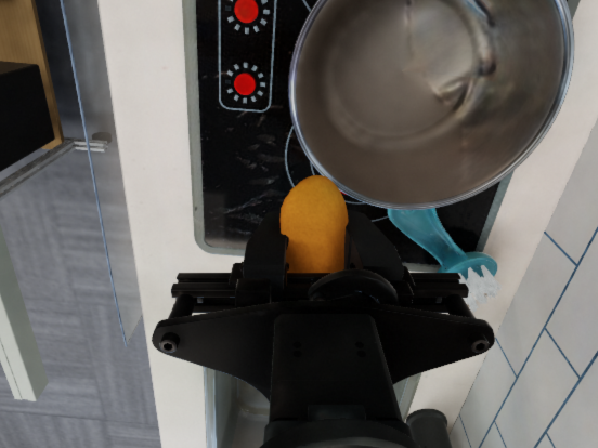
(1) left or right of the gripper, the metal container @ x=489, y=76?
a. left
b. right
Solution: b
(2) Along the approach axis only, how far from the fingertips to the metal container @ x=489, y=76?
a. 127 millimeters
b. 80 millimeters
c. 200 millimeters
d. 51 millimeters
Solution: d
